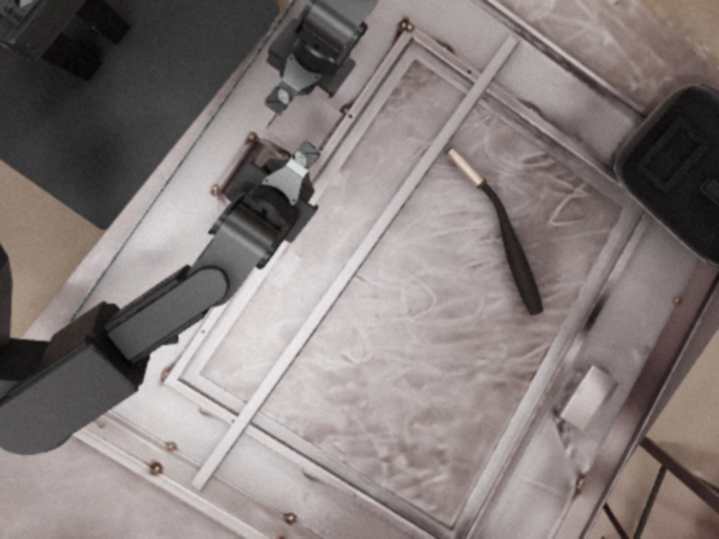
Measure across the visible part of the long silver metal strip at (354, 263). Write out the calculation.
Real span ≈ 85.6 cm
Opposite edges: (196, 487), (514, 39)
Apparent span = sqrt((514 - 196)^2 + (487 - 39)^2) = 549 px
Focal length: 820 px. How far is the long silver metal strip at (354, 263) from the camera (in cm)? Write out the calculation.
Distance = focal length * real span / apparent span = 820 * 85.6 / 549 = 127.9 cm
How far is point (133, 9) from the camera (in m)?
1.692
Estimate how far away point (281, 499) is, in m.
1.278
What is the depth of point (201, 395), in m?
1.242
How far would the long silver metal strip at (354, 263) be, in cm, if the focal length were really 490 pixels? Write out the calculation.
Distance = focal length * real span / apparent span = 490 * 85.6 / 549 = 76.4 cm
